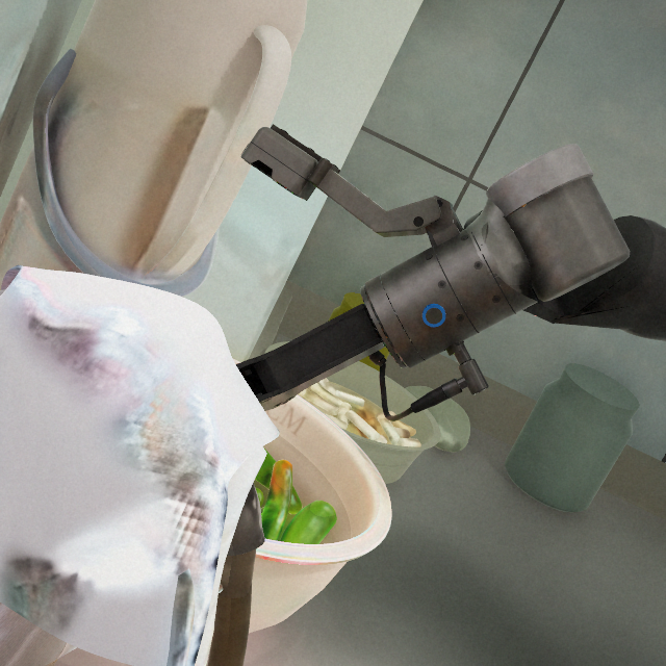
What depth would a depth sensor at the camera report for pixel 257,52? 1.23 metres
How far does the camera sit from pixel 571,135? 1.63 metres
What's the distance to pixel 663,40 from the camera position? 1.59 metres
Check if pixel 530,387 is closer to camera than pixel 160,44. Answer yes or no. no
